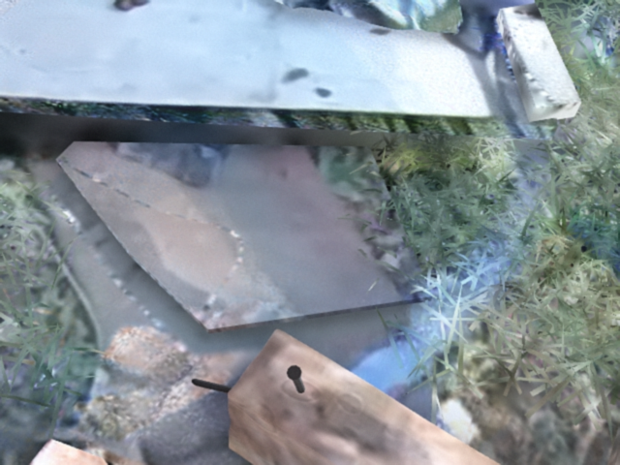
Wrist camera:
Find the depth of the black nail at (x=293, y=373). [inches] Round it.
10 inches
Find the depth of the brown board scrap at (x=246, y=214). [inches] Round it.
15 inches
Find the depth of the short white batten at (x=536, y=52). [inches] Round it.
15 inches
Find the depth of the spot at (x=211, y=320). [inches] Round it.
14 inches
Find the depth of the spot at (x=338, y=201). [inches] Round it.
16 inches
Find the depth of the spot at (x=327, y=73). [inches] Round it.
15 inches
